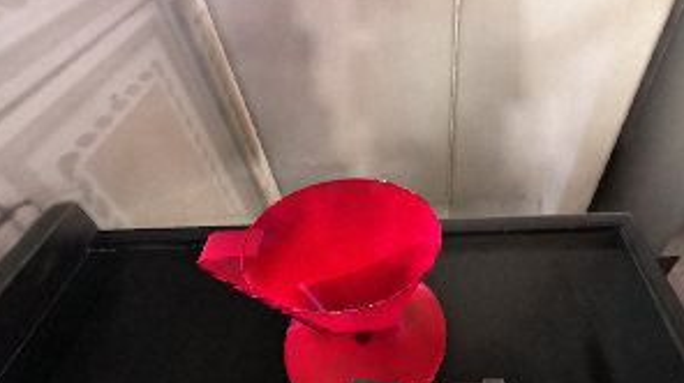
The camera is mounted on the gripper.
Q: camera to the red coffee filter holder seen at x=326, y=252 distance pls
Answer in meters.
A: 0.300
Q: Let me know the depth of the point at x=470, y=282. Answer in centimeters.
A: 34.5
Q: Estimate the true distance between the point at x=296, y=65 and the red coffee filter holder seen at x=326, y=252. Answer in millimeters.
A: 450
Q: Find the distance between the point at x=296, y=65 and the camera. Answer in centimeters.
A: 66.7
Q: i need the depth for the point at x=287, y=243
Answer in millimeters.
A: 282
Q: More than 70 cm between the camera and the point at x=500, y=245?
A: no
